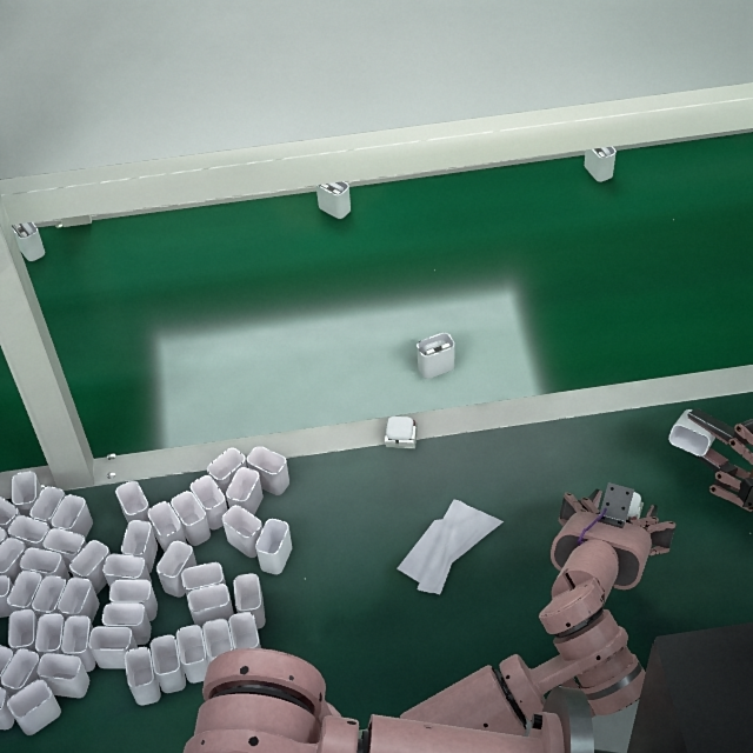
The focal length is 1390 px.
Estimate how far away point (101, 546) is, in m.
1.536
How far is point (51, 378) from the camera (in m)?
1.475
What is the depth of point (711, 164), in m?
1.928
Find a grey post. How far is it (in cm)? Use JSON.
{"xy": [46, 371], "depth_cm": 146.5}
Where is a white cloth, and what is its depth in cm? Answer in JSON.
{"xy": [422, 561], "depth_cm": 155.0}
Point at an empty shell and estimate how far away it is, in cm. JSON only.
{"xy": [250, 600], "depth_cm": 153.0}
